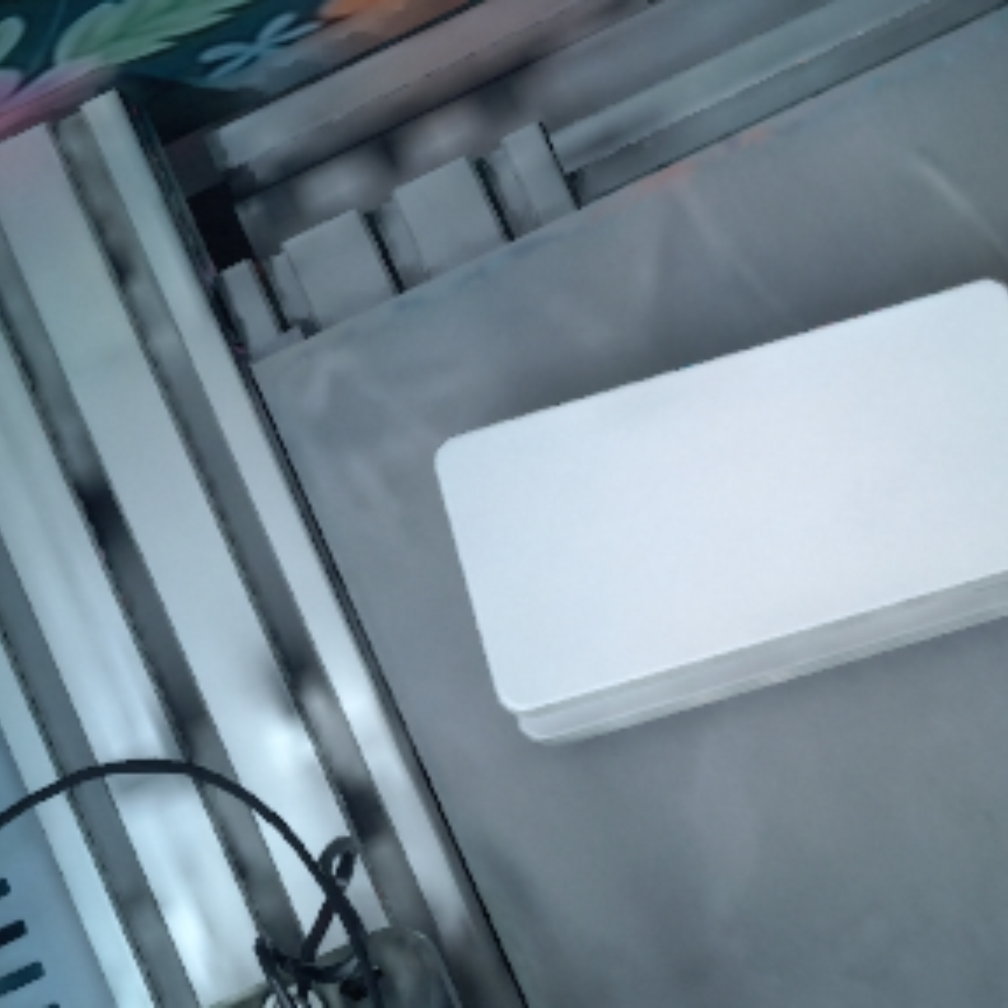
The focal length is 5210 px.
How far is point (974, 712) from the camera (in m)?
1.235
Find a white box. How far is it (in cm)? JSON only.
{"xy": [904, 512], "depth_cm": 118.9}
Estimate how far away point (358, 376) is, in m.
1.263
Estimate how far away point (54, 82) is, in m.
1.271
